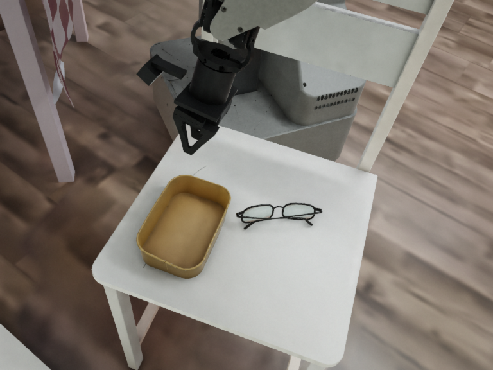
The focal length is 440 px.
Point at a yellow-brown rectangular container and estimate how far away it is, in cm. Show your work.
Position in the image: (195, 220)
Endpoints: (161, 270), (203, 179)
Apparent size = √((203 - 161)² + (270 - 179)²) = 100 px
Real size ≈ 17.2 cm
Depth = focal length · real size / apparent size = 440 · 17.2 / 100 = 75.7 cm
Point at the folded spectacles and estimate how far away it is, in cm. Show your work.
Position in the image: (302, 213)
Endpoints: (239, 217), (321, 213)
Apparent size = √((321 - 239)² + (217 - 213)²) = 82 px
Real size ≈ 14.3 cm
Depth = focal length · real size / apparent size = 440 · 14.3 / 82 = 76.7 cm
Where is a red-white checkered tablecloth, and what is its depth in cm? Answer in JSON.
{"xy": [60, 38], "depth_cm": 105.8}
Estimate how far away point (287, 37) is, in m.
0.74
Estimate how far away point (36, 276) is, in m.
1.13
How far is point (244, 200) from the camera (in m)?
0.80
